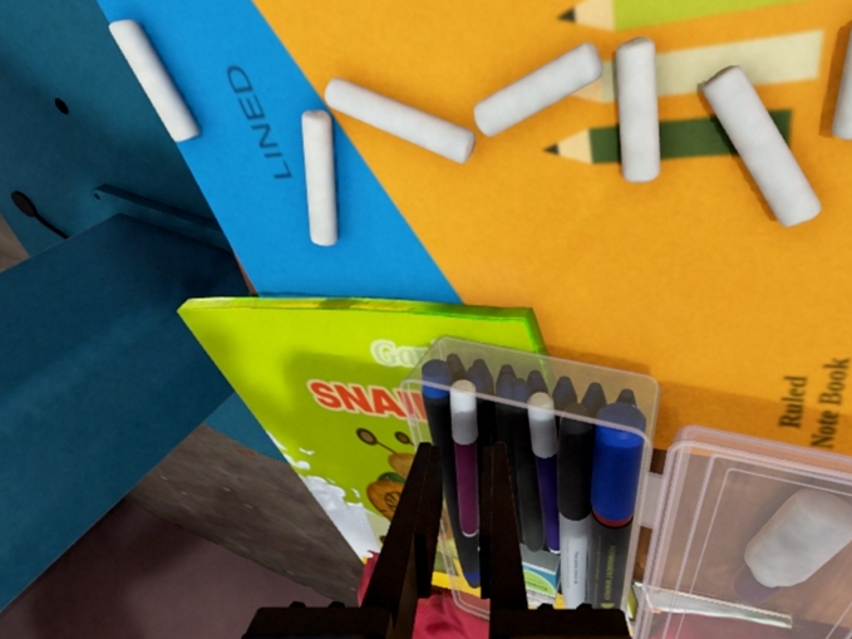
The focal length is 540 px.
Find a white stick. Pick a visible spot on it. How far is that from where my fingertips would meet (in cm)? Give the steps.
Where the fingertips would meet: at (462, 474), depth ≈ 17.8 cm
White stick: at (437, 141), depth ≈ 14.7 cm
Forward = object depth - fingertip depth = 14.7 - 17.8 = -3.1 cm
Right of the fingertips ≈ -0.5 cm
Down from the fingertips ≈ -9.8 cm
Distance = sqrt(forward^2 + right^2 + down^2) = sqrt((-3.1)^2 + (-0.5)^2 + (-9.8)^2) = 10.3 cm
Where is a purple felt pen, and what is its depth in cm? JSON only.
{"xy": [467, 455], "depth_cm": 19.2}
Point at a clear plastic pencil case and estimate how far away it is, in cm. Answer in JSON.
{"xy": [756, 504], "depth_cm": 16.4}
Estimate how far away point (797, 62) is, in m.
0.114
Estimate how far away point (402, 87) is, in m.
0.151
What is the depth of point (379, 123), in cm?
15.1
